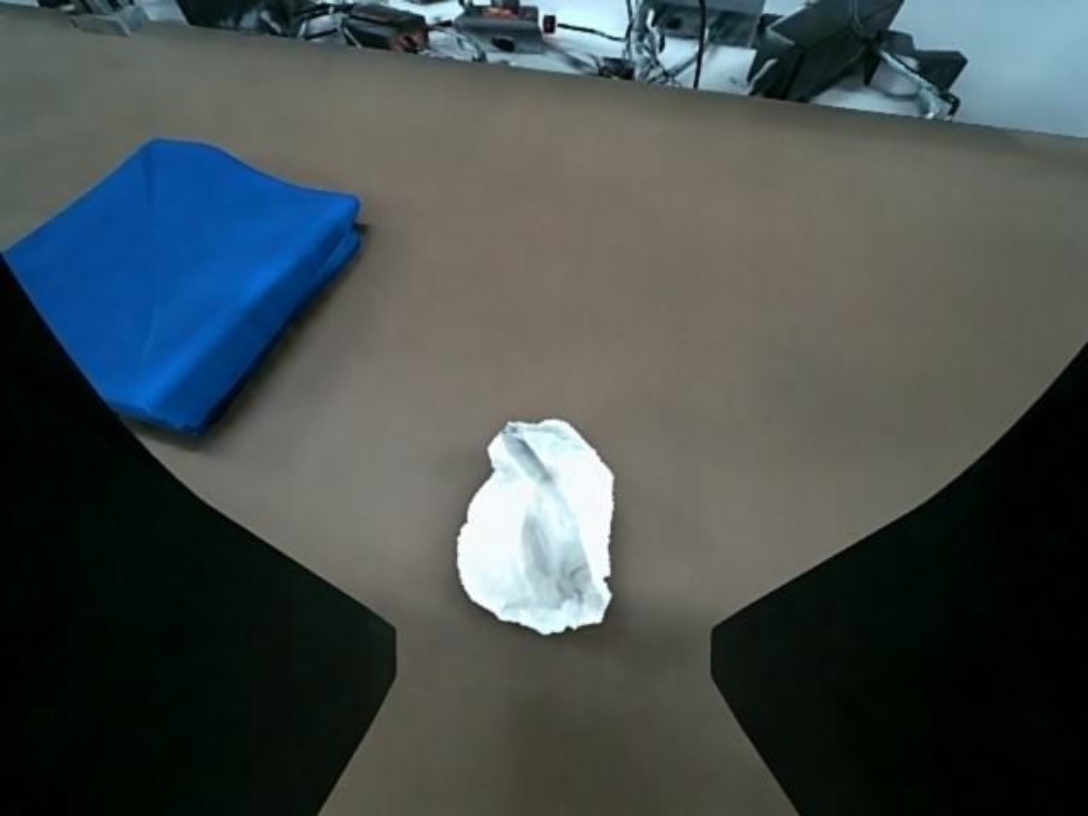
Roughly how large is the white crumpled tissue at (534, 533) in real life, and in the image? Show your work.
Physical size ≈ 7.8 cm
Edges: (533, 627), (537, 423)
Size in pixels = √((537 − 533)² + (627 − 423)²) = 204 px
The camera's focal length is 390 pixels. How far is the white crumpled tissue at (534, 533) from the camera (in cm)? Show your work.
Distance = focal length × physical size / size in pixels = 390 × 7.8 / 204 = 14.9 cm
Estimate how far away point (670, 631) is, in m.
0.162
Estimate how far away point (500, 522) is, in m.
0.159
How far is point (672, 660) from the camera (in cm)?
15.7
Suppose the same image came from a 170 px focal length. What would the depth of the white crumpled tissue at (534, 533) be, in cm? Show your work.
Distance = focal length × physical size / size in pixels = 170 × 7.8 / 204 = 6.5 cm
